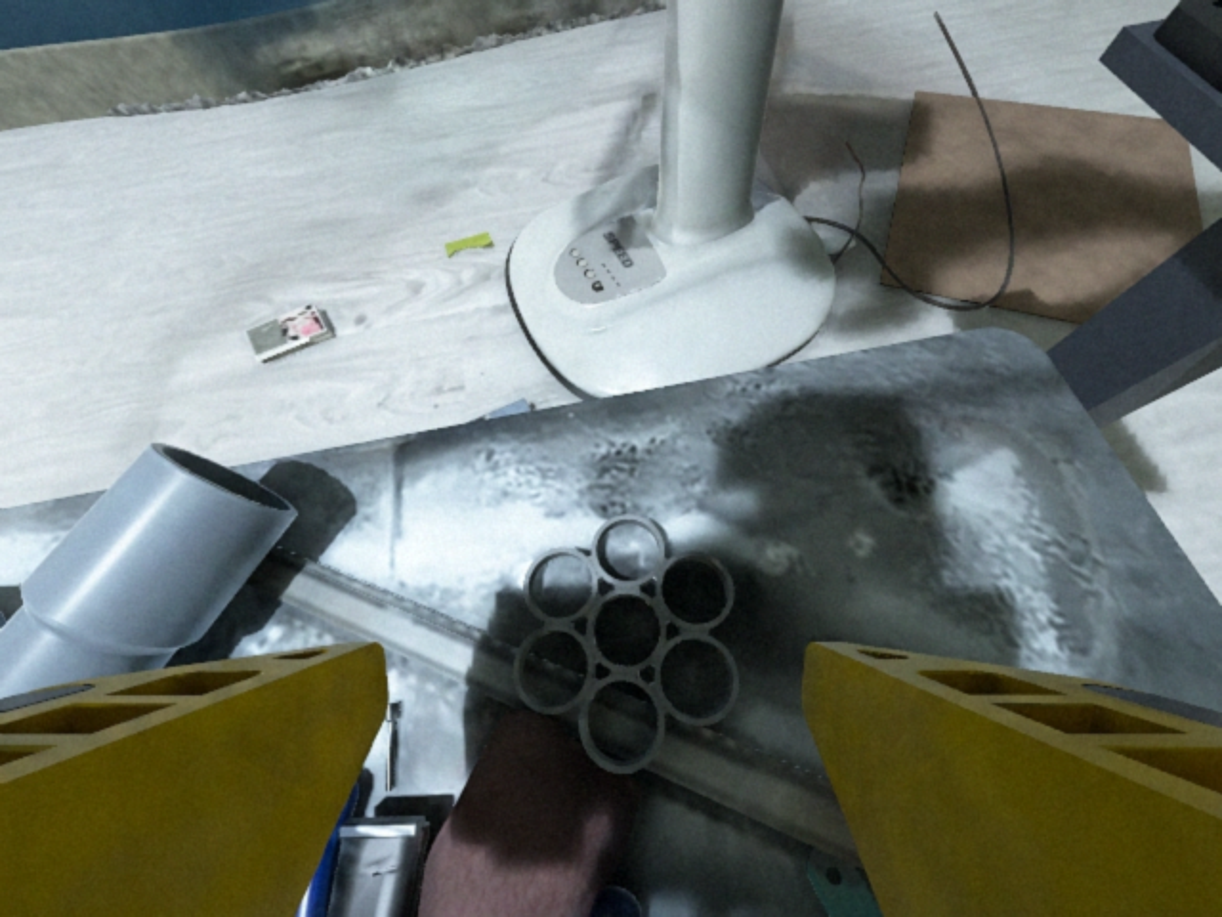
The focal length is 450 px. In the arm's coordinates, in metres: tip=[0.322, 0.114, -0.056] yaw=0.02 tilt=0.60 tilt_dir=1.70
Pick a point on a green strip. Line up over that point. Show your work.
Green strip: at (854, 904)
Where the gripper would land: (611, 668)
Error right in the image ≈ 0.054 m
Error up in the image ≈ -0.048 m
Image right, in the arm's axes = (cos(yaw), sin(yaw)) = (cos(0.02), sin(0.02)) = (1.000, 0.020)
Image up, in the arm's axes = (-sin(yaw), cos(yaw)) = (-0.020, 1.000)
Move = error right × image right + error up × image up = 0.054 × (1.000, 0.020) + (-0.048) × (-0.020, 1.000) = (0.055, -0.047) m
New position = tip + move = (0.322, 0.114) + (0.055, -0.047) = (0.377, 0.067) m
Length of the move = √(0.055² + (-0.047)²) = 0.072 m
Already lined up (within 0.02 m)? 0.072 ≥ 0.02, so no
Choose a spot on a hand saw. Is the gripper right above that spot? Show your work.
Hand saw: at (380, 858)
Where the gripper would land: (611, 668)
Error right in the image ≈ -0.054 m
Error up in the image ≈ -0.040 m
Image right, in the arm's axes = (cos(yaw), sin(yaw)) = (cos(0.02), sin(0.02)) = (1.000, 0.020)
Image up, in the arm's axes = (-sin(yaw), cos(yaw)) = (-0.020, 1.000)
Move = error right × image right + error up × image up = -0.054 × (1.000, 0.020) + (-0.040) × (-0.020, 1.000) = (-0.053, -0.041) m
New position = tip + move = (0.322, 0.114) + (-0.053, -0.041) = (0.269, 0.073) m
Length of the move = √((-0.053)² + (-0.041)²) = 0.067 m
Lined up (within 0.02 m)? 0.067 ≥ 0.02, so no
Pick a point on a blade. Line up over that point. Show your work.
Blade: at (333, 602)
Where the gripper would land: (611, 668)
Error right in the image ≈ -0.086 m
Error up in the image ≈ 0.018 m
Image right, in the arm's axes = (cos(yaw), sin(yaw)) = (cos(0.02), sin(0.02)) = (1.000, 0.020)
Image up, in the arm's axes = (-sin(yaw), cos(yaw)) = (-0.020, 1.000)
Move = error right × image right + error up × image up = -0.086 × (1.000, 0.020) + 0.018 × (-0.020, 1.000) = (-0.086, 0.016) m
New position = tip + move = (0.322, 0.114) + (-0.086, 0.016) = (0.236, 0.130) m
Length of the move = √((-0.086)² + 0.016²) = 0.087 m
Already lined up (within 0.02 m)? 0.087 ≥ 0.02, so no
